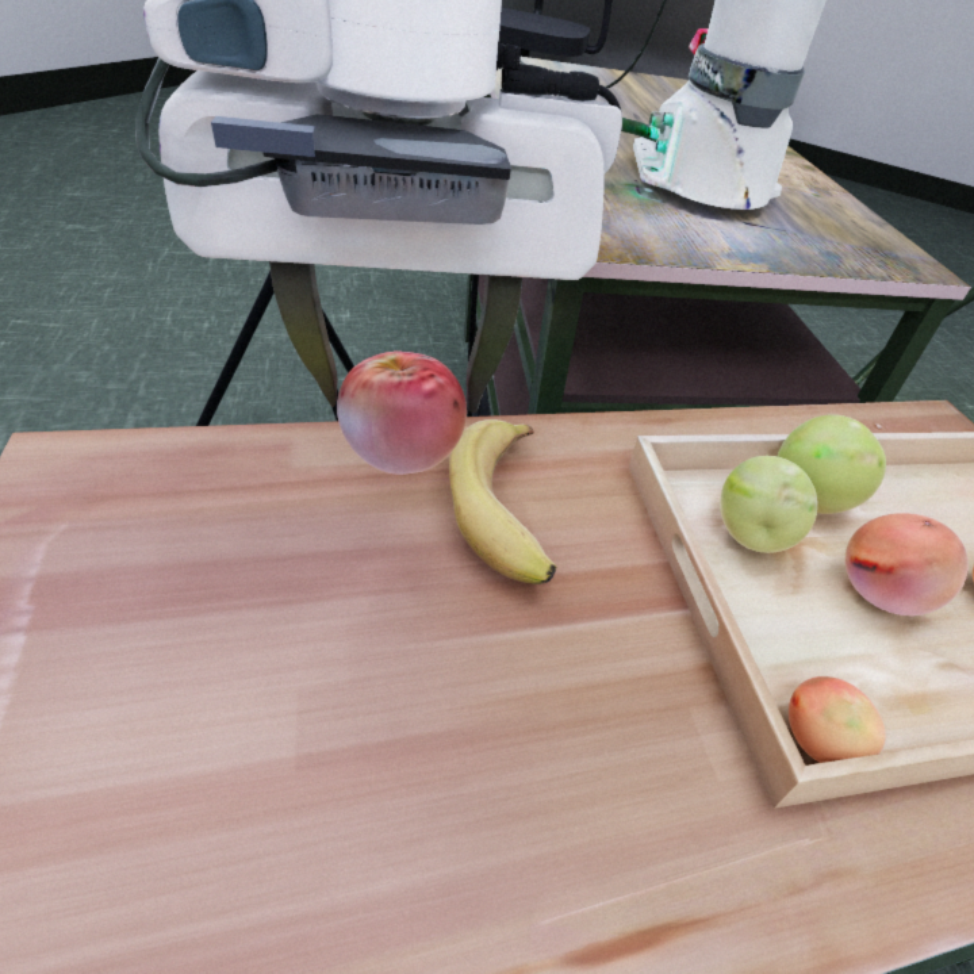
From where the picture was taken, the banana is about 43.2 centimetres away.
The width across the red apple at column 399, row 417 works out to 7.5 centimetres.
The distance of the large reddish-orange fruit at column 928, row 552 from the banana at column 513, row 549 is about 27.8 centimetres.
